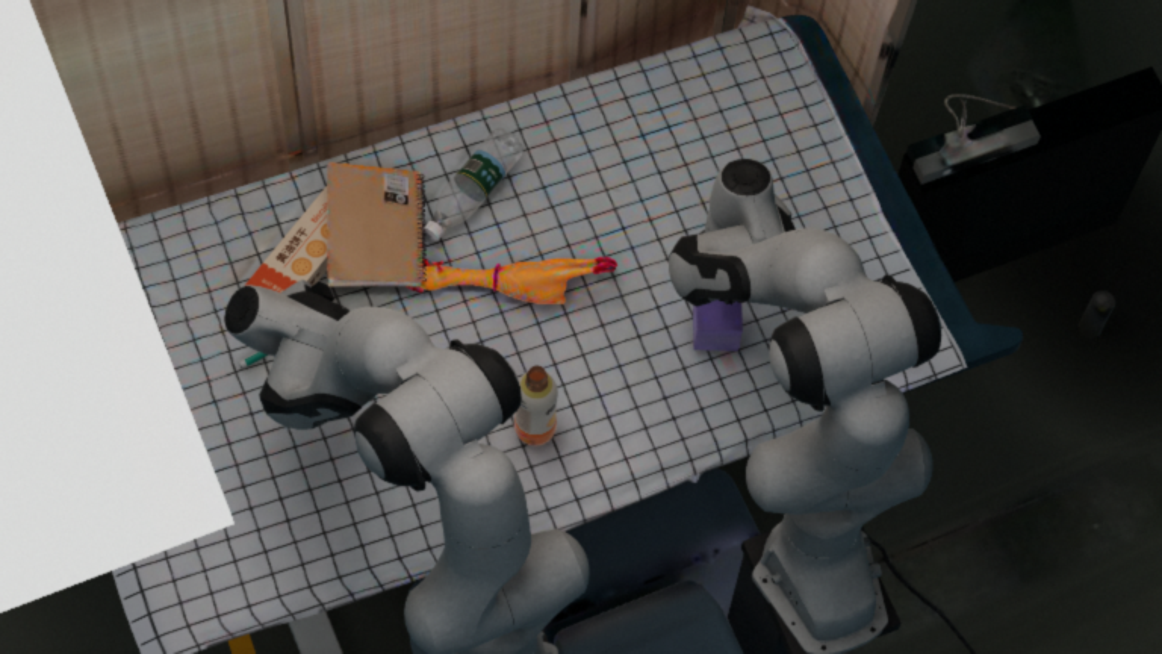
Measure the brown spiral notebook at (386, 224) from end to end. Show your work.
Real span ≈ 15.6 cm
Edges: (326, 224), (425, 224)
Span in pixels = 425 − 326 = 99 px
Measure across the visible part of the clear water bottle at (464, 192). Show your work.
Real span ≈ 19.9 cm
Edges: (438, 225), (514, 134)
Span in pixels = √((514 − 438)² + (225 − 134)²) = 119 px
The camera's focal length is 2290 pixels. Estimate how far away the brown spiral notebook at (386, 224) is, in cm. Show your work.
Distance = focal length × real span ÷ span in pixels = 2290 × 15.6 ÷ 99 = 360.8 cm
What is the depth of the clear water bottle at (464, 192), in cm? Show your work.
Distance = focal length × real span ÷ span in pixels = 2290 × 19.9 ÷ 119 = 382.9 cm
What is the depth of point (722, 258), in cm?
307.0
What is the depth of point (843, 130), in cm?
381.6
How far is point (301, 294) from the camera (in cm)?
318.6
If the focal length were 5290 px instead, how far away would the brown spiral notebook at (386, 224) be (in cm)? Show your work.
Distance = focal length × real span ÷ span in pixels = 5290 × 15.6 ÷ 99 = 833.6 cm
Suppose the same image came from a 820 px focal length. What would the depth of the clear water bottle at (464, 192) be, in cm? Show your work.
Distance = focal length × real span ÷ span in pixels = 820 × 19.9 ÷ 119 = 137.1 cm
